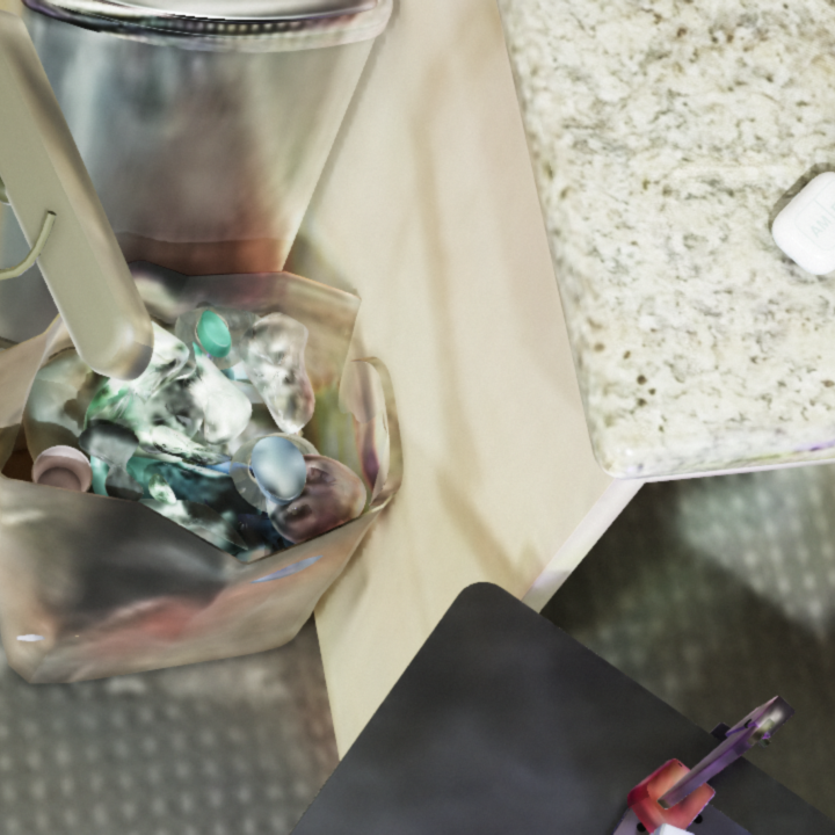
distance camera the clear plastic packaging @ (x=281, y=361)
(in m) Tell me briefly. The estimated depth of the clear plastic packaging @ (x=281, y=361) from the camera is 2.23 meters.
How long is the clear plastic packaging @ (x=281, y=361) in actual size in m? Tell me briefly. End to end, the clear plastic packaging @ (x=281, y=361) spans about 0.10 meters.
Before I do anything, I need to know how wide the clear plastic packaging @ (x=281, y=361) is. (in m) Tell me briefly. The real-world width of the clear plastic packaging @ (x=281, y=361) is close to 0.05 meters.
